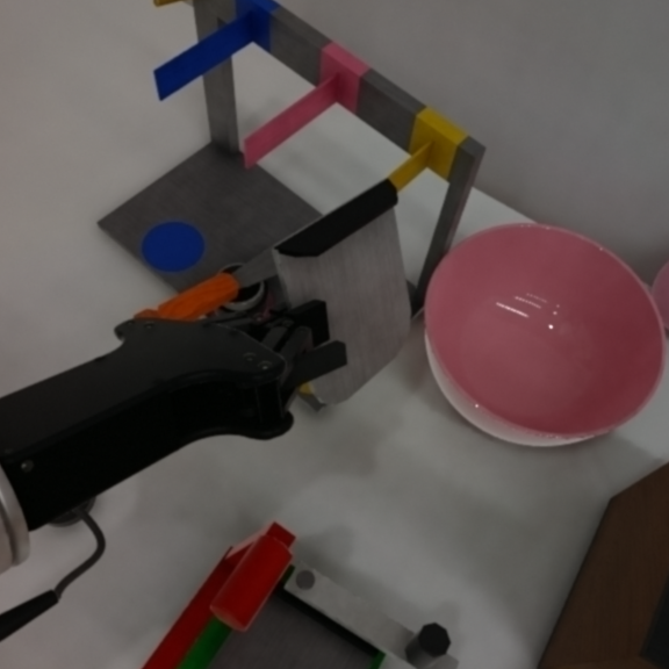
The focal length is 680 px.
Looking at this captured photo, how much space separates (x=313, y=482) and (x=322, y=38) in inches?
10.27

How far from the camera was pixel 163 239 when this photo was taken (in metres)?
0.497

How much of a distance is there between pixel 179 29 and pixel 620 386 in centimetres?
47.7

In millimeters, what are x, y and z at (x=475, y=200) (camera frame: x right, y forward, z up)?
(113, 546, 107)

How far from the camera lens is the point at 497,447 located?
0.444 m

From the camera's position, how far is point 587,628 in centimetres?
33.6

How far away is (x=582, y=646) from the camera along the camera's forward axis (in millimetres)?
328

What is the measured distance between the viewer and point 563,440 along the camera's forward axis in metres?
0.380

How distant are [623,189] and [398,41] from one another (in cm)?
20.2

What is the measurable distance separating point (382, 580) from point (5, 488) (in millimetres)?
267

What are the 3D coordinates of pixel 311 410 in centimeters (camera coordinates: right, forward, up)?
(-1.5, 44.4, -5.0)

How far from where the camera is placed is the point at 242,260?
49.2 centimetres

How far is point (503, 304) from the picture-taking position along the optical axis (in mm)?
480

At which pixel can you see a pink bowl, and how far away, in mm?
[517,315], 480 mm

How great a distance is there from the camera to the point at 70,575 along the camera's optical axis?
0.233 meters

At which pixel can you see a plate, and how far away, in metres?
(366, 267), 0.320 metres

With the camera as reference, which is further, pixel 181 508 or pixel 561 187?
pixel 561 187

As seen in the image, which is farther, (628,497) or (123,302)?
(123,302)

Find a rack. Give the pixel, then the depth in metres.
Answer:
[241,211], 0.514 metres

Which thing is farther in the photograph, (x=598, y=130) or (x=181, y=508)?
(x=598, y=130)
